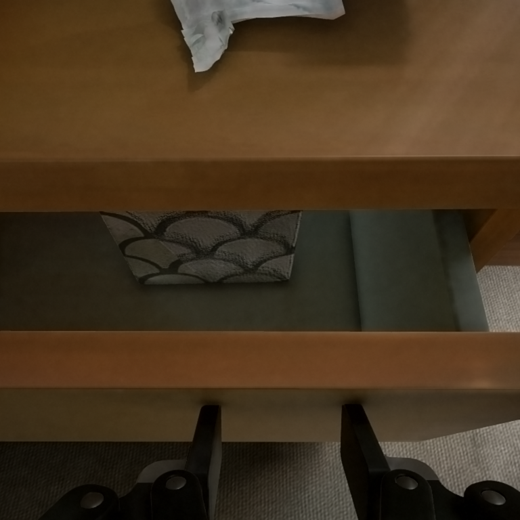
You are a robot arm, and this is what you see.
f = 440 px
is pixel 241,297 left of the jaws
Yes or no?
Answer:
yes
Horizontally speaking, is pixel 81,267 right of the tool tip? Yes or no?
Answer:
no
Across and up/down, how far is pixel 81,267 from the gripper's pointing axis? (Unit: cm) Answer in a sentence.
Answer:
To center pixel 81,267 on the tool axis, the gripper moves 14.5 cm left and 1.8 cm up.
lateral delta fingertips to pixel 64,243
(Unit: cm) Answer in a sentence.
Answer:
The TCP must translate sideways to align with pixel 64,243, by 16.2 cm left.
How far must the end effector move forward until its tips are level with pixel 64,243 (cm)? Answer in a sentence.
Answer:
The gripper's remaining advance to be level with pixel 64,243 is 20.2 cm.
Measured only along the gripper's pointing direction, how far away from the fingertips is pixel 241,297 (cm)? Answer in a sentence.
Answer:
The forward distance from the fingertips along the gripper's pointing direction to pixel 241,297 is 17.5 cm.
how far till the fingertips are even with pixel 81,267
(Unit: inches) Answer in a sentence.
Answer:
To be level with pixel 81,267, the gripper must still advance 7.5 in.
